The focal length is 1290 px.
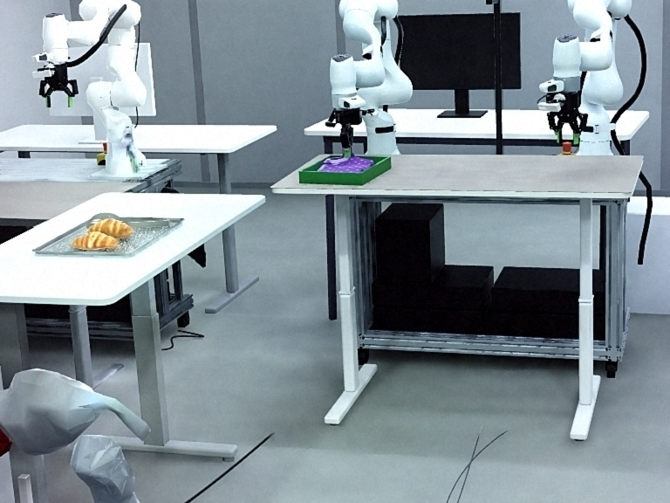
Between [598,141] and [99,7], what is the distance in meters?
1.98

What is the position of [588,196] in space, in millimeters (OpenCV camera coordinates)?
(800, -172, 4082)

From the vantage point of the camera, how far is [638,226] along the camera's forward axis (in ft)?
18.20

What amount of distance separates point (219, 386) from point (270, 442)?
2.016 feet

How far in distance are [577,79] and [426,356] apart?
1463 millimetres

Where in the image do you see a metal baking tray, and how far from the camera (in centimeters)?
(77,229), 390.7 centimeters

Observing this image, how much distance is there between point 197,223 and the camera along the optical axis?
12.904 ft

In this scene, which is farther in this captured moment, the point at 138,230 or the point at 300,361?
the point at 300,361

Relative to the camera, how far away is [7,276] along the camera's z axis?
3448mm

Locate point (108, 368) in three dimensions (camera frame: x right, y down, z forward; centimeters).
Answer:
(-92.0, 47.7, 525.4)

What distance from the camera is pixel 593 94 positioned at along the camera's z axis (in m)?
4.69

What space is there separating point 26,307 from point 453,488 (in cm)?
234.6

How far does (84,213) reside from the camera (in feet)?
13.59

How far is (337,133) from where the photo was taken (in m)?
5.54

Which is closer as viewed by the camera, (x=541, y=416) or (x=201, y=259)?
(x=541, y=416)

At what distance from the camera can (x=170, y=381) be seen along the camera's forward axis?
511.3cm

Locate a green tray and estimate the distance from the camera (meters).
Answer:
[382, 165], 4.509 meters

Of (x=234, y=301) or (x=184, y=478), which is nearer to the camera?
(x=184, y=478)

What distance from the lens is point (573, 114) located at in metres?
4.28
